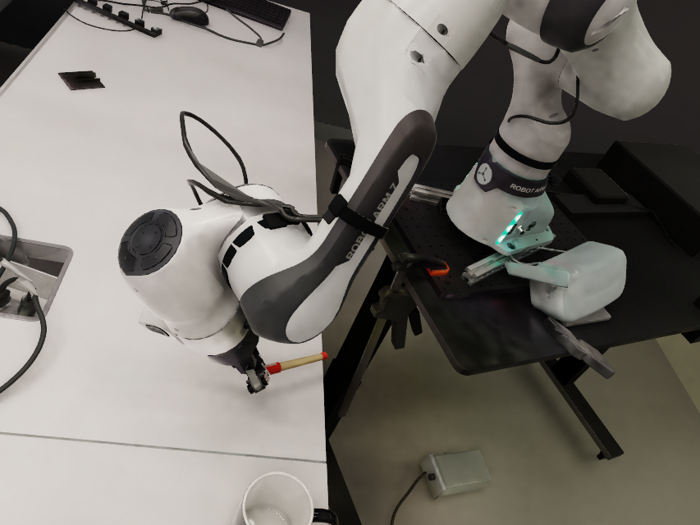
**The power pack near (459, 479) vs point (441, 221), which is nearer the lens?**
point (441, 221)

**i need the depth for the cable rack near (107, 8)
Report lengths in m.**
1.51

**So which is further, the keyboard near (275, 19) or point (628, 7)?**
keyboard near (275, 19)

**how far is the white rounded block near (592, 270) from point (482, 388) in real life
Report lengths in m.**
1.13

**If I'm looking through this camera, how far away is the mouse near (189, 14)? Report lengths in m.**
1.63

